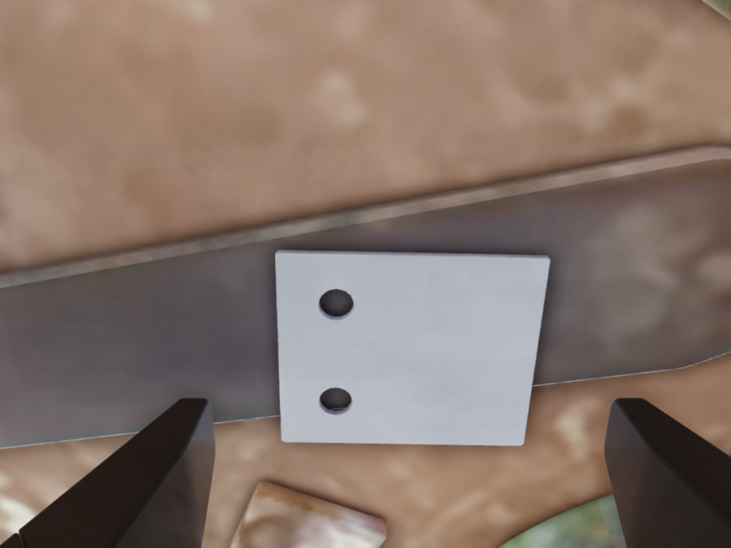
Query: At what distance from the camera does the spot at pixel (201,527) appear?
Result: 4.1 inches.
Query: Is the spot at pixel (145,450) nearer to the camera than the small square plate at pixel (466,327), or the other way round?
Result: The spot at pixel (145,450).
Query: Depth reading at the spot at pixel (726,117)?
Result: 4.6 inches.
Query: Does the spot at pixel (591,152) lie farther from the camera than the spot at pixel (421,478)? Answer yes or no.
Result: No.
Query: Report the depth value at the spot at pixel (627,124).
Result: 4.6 inches.
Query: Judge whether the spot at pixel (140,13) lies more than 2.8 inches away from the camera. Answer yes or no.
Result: Yes.
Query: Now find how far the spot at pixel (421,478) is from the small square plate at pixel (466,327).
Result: 1.5 inches.
